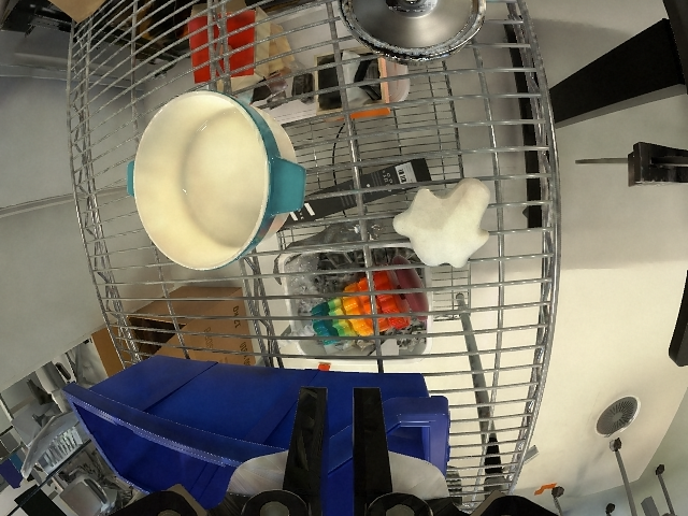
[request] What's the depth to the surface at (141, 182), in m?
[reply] 0.209m.
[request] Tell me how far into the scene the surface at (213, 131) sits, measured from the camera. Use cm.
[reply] 23.7cm.
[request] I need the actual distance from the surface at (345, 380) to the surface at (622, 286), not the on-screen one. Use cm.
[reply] 110.1cm.
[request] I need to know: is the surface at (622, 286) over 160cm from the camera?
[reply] No.
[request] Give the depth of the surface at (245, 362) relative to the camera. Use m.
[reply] 1.152m.
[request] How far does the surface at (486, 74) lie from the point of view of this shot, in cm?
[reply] 74.5cm.
